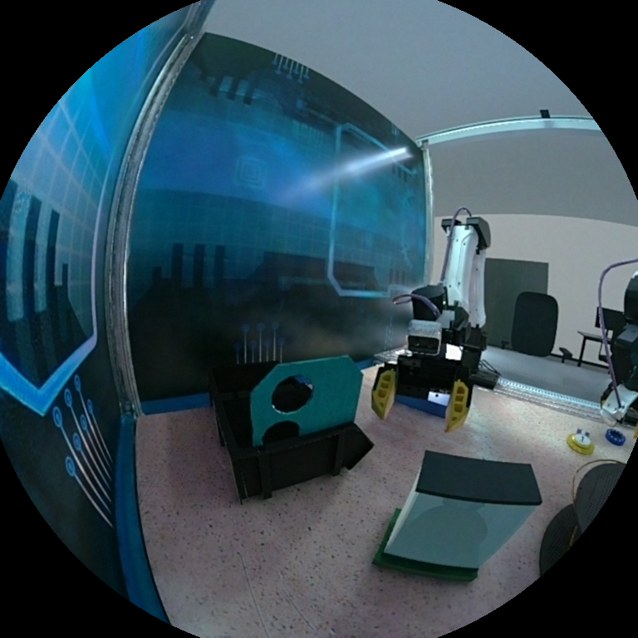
**how far away is the teal octagonal panel at (x=342, y=403) from the camera in this shot
Give it in cm. Answer in JSON.**
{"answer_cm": 23.6}

**How far back from the lens is the spot at (x=304, y=476)? Give it in cm. Answer in JSON.**
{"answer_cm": 23.2}

**Less than 6 centimeters from the camera: is that where the cover at (x=445, y=488) is? Answer in JSON.**
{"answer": false}

**I want to know how far the spot at (x=341, y=277) is from the camera. Give it in cm. Answer in JSON.**
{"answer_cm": 63.8}

**From where this photo was taken, how far away is the plinth at (x=394, y=562)? Give it in cm. Answer in JSON.**
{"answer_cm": 11.4}

**Give me the range from the camera to the spot at (x=230, y=193). Give it in cm. Answer in JSON.**
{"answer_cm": 41.2}

**What's the camera depth reading for the spot at (x=375, y=468)? Give it in cm. Answer in JSON.**
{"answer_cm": 26.2}

**How much distance separates the camera from the spot at (x=379, y=487)? Give it in cm. Answer in JSON.**
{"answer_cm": 22.6}

